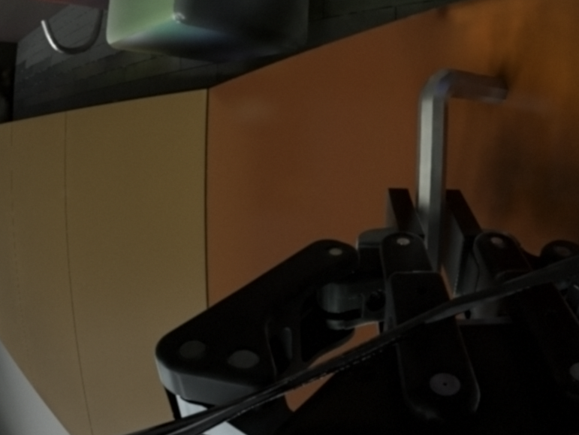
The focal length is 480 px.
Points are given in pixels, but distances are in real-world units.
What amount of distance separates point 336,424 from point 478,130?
13.6 centimetres

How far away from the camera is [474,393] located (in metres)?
0.069

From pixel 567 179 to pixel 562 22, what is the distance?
2.08 inches

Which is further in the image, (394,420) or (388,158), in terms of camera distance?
(388,158)

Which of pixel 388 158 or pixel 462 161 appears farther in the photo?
pixel 388 158

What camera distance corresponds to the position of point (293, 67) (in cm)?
31.9

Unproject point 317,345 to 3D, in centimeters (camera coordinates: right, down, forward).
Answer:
(0.7, 3.3, 12.4)

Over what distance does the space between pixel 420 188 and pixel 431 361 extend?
0.274 feet

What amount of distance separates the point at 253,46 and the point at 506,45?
650 millimetres

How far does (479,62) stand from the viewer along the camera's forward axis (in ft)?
0.555

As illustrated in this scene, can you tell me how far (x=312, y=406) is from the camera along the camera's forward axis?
0.078 m

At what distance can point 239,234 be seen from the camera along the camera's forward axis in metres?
0.432

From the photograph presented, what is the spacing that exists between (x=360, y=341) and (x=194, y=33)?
55.0cm

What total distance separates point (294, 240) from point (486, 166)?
0.575ft

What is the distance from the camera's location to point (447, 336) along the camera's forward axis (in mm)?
82

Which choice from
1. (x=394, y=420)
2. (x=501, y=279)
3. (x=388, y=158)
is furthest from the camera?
(x=388, y=158)

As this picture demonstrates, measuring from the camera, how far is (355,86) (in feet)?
0.820

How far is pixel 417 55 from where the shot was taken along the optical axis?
0.665 feet

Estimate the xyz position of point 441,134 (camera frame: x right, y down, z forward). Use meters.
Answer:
(0.048, -0.026, 0.146)

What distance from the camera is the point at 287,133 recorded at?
0.331 meters

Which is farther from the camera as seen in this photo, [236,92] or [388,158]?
[236,92]

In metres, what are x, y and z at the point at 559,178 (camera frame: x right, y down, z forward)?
(0.088, -0.012, 0.141)

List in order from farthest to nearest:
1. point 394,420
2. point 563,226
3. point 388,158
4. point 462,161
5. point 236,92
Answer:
point 236,92 > point 388,158 > point 462,161 > point 563,226 > point 394,420
